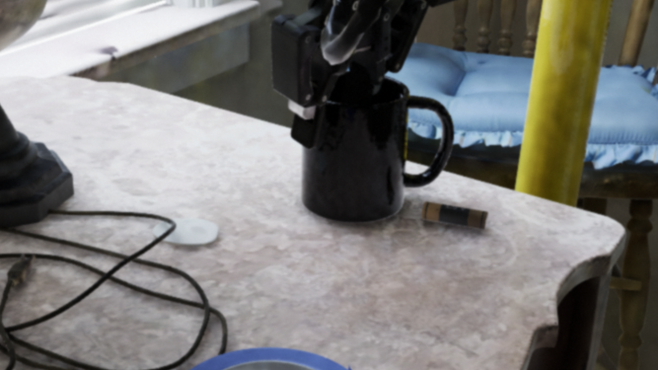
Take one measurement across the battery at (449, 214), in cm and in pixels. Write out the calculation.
Physical size ≈ 5.1 cm
Edge pixels: (422, 210), (488, 221)
Size in the image = √((488 - 422)² + (221 - 210)²) = 67 px
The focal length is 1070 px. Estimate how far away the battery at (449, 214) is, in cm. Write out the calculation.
Distance = focal length · physical size / size in the image = 1070 · 5.1 / 67 = 81.4 cm
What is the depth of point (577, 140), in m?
1.028
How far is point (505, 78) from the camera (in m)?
1.475
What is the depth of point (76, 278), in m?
0.733
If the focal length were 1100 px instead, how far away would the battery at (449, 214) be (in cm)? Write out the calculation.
Distance = focal length · physical size / size in the image = 1100 · 5.1 / 67 = 83.7 cm
